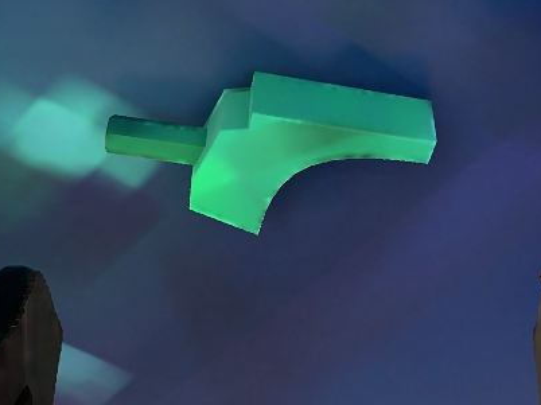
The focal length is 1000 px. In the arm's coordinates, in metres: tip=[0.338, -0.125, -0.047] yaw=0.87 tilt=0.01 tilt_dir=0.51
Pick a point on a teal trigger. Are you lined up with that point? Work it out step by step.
Teal trigger: pixel (292, 136)
Where the gripper would land: (297, 172)
Offset right in the picture ≈ -0.001 m
Offset up in the picture ≈ 0.007 m
Picture right, in the arm's axes = (cos(yaw), sin(yaw)) = (cos(0.87), sin(0.87)) = (0.645, 0.764)
Picture up, in the arm's axes = (-sin(yaw), cos(yaw)) = (-0.764, 0.645)
Move = offset right × picture right + offset up × picture up = -0.001 × (0.645, 0.764) + 0.007 × (-0.764, 0.645) = (-0.006, 0.004) m
Target = tip + move = (0.338, -0.125) + (-0.006, 0.004) = (0.332, -0.121) m
Distance to move = √((-0.006)² + 0.004²) = 0.007 m
Lined up (within 0.02 m)? 0.007 < 0.02, so yes
